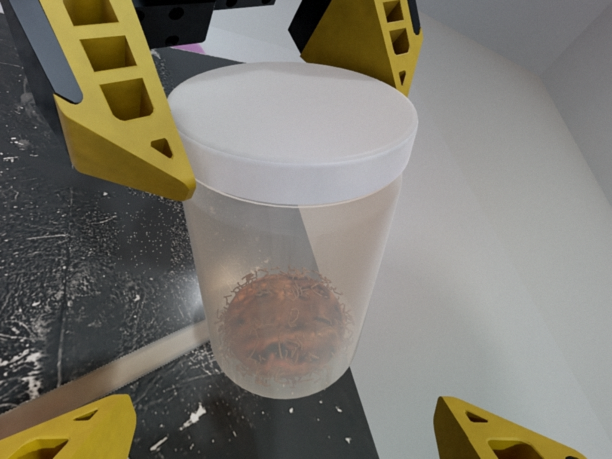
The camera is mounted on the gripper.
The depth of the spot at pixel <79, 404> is 24.4 centimeters.
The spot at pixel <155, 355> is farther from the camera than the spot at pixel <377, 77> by 12.2 centimeters.
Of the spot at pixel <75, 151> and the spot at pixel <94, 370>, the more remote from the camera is the spot at pixel <94, 370>.
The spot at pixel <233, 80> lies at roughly 14.3 centimeters from the camera.
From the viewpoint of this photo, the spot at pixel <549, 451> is 8.9 centimeters away.
